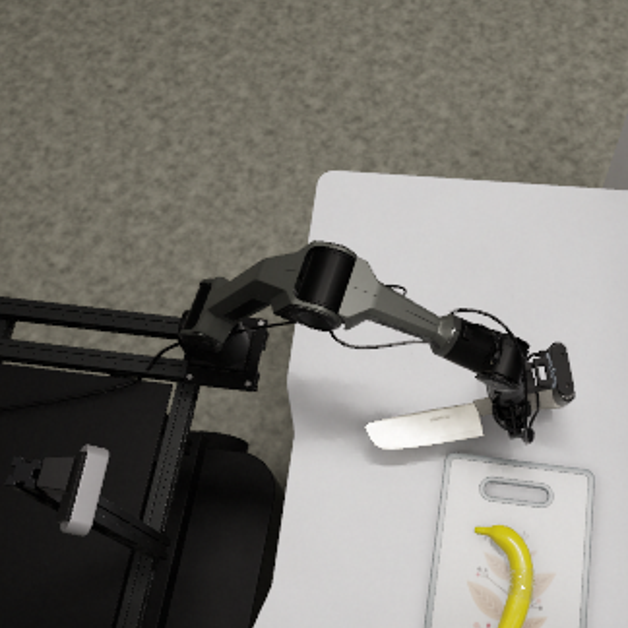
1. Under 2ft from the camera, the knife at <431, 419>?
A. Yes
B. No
B
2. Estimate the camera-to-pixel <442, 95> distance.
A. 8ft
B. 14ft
A
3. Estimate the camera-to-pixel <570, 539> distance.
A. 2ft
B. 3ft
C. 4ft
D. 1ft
C
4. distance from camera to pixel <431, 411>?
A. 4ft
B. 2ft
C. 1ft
A
